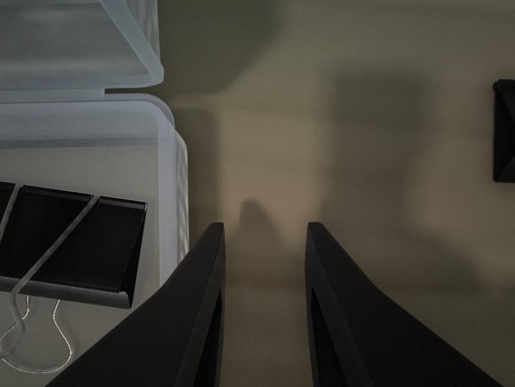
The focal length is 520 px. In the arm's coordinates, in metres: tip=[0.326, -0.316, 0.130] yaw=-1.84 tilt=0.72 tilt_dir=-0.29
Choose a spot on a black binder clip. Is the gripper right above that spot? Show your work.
Black binder clip: pixel (101, 251)
Where the gripper would land: (262, 240)
Gap right in the picture ≈ -0.043 m
Gap up in the picture ≈ -0.002 m
Picture right, in the arm's axes = (cos(yaw), sin(yaw)) = (cos(-1.84), sin(-1.84)) = (-0.266, -0.964)
Picture up, in the arm's axes = (-sin(yaw), cos(yaw)) = (0.964, -0.266)
Move = gap right * picture right + gap up * picture up = -0.043 * (-0.266, -0.964) + (-0.002) * (0.964, -0.266) = (0.010, 0.042) m
New position = tip + move = (0.326, -0.316) + (0.010, 0.042) = (0.336, -0.274) m
Length of the move = sqrt(0.010^2 + 0.042^2) = 0.043 m
Lined up (within 0.02 m)? 0.043 >= 0.02, so no
